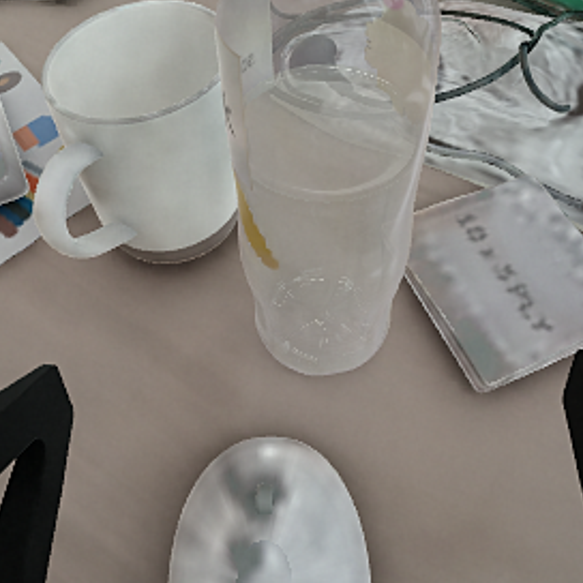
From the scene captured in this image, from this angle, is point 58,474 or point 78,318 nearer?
point 58,474

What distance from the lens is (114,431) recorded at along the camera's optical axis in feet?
0.881

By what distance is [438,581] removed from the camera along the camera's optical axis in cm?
22.9

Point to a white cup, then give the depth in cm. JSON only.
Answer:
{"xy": [131, 95], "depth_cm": 30.4}

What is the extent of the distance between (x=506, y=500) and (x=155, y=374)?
0.556 feet

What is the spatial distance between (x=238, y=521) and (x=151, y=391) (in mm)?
90

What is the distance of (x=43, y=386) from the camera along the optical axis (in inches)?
4.15

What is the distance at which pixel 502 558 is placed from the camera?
0.761 ft

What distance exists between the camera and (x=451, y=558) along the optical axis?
0.768ft

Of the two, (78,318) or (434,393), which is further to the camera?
(78,318)

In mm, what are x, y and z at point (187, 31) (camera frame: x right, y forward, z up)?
(-52, 273, 126)

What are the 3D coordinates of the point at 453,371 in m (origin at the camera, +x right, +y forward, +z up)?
(0.075, 0.278, -0.040)

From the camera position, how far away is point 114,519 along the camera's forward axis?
247 millimetres

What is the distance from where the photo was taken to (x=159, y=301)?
0.998 ft

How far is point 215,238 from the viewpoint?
0.308 m

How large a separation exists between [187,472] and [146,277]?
10.6 cm

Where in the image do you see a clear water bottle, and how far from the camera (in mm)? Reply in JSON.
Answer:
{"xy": [303, 155], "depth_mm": 151}

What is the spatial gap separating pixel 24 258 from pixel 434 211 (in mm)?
227
